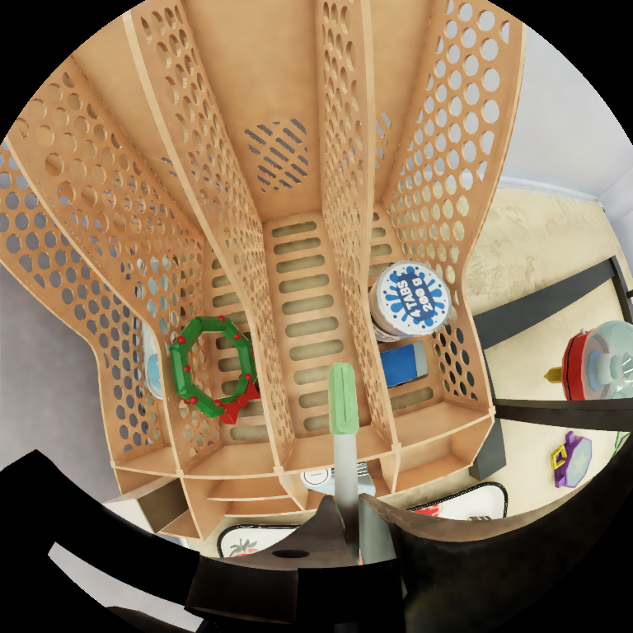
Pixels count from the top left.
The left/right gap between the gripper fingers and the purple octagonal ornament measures 14 in to the right.
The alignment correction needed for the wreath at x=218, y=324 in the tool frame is 4 in to the left and 2 in up.
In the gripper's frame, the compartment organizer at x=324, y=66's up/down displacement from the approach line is 9 in up.
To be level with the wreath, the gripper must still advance 5 in.
